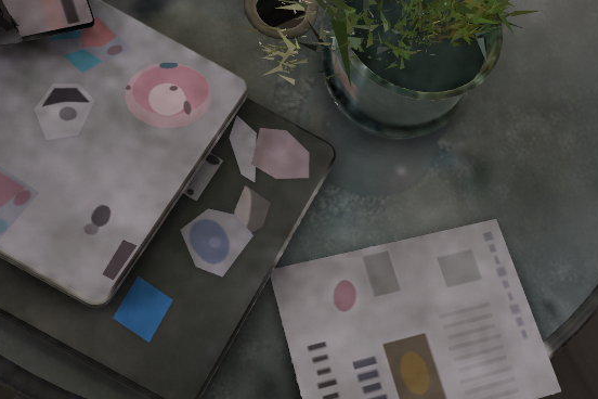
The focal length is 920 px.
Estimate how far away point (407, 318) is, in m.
0.747
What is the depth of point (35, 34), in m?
0.702
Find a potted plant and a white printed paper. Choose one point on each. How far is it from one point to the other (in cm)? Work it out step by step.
Potted plant: pixel (395, 82), depth: about 75.0 cm
White printed paper: pixel (438, 363), depth: about 73.5 cm
Difference across the image: about 22.6 cm
Depth difference = 75.0 - 73.5 = 1.5 cm
Distance = sqrt(difference across the image^2 + depth difference^2) = sqrt(22.6^2 + 1.5^2) = 22.6 cm
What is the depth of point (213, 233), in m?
0.715
